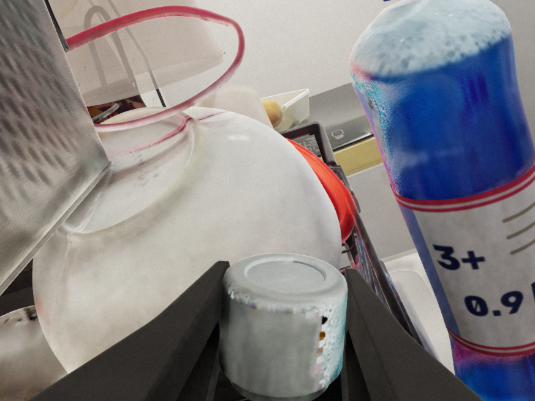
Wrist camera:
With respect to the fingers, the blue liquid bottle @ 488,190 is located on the right.
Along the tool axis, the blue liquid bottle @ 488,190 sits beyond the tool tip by 82 mm.
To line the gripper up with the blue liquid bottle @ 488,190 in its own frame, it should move 84 mm to the right and 19 mm down.
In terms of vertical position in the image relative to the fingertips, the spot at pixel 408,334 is further down.
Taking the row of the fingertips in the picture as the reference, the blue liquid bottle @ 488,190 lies above it.
